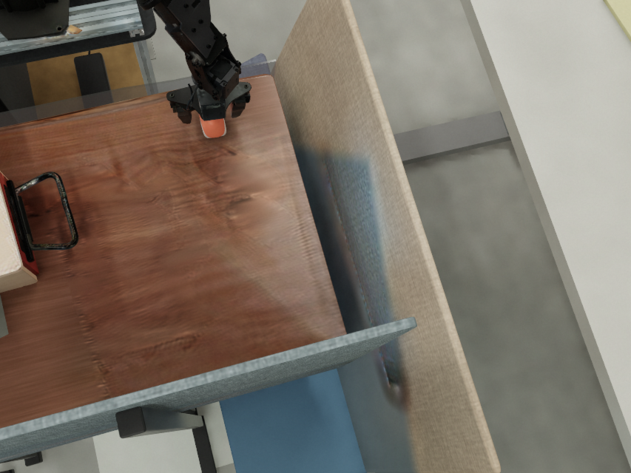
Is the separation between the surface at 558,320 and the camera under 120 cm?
nope
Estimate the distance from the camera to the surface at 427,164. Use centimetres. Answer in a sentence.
The depth is 172.6 cm.
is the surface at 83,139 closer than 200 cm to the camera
yep
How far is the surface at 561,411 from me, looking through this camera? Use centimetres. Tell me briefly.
Maybe 160.3 cm.
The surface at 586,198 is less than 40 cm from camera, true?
nope
